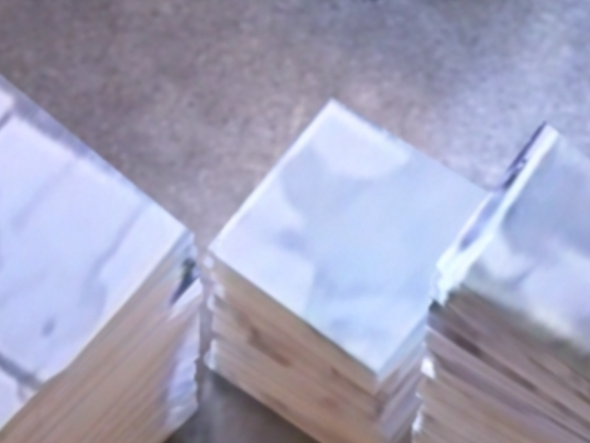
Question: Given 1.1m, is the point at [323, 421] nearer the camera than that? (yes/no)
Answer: No

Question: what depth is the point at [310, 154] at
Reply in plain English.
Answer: Relative to the camera, the point at [310, 154] sits at a depth of 2.22m.

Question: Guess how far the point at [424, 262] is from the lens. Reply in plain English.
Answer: From where the picture was taken, the point at [424, 262] is about 2.19m away.

